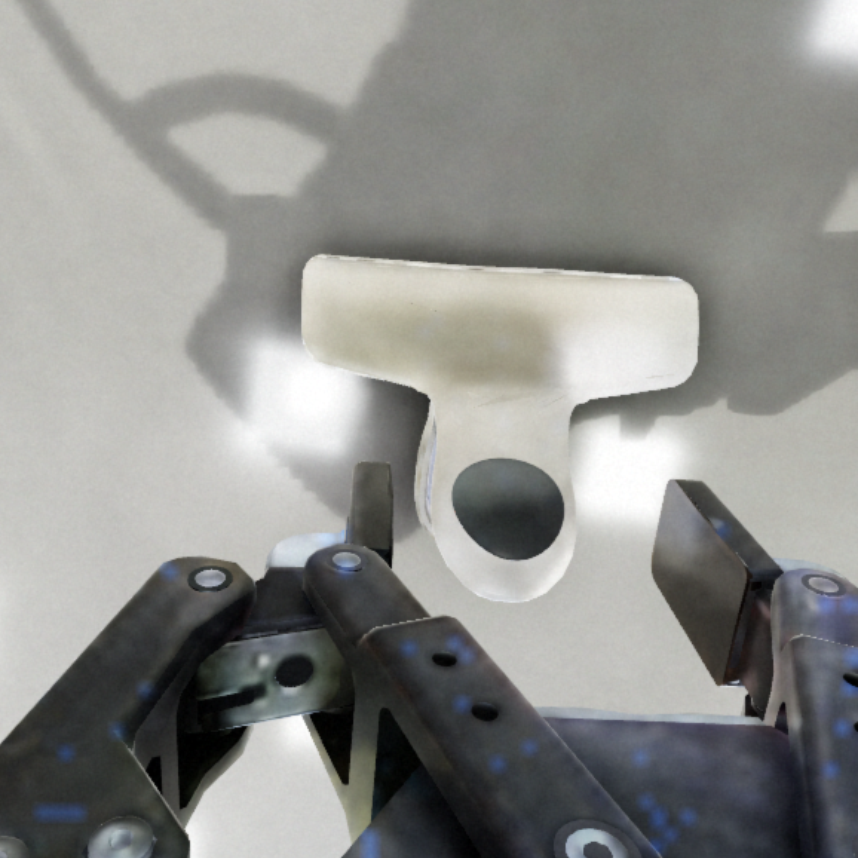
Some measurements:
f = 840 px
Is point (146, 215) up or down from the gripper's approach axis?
up

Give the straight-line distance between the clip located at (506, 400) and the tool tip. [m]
about 0.025 m

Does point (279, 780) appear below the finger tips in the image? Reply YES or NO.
YES

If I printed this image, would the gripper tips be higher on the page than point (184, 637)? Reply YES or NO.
YES

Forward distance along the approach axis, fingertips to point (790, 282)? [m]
about 0.044 m

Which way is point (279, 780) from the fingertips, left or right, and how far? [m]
0.056 m to the left

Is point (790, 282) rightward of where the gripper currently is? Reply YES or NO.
YES

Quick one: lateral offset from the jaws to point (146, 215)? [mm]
81 mm to the left

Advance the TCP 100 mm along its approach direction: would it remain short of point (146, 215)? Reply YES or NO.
NO

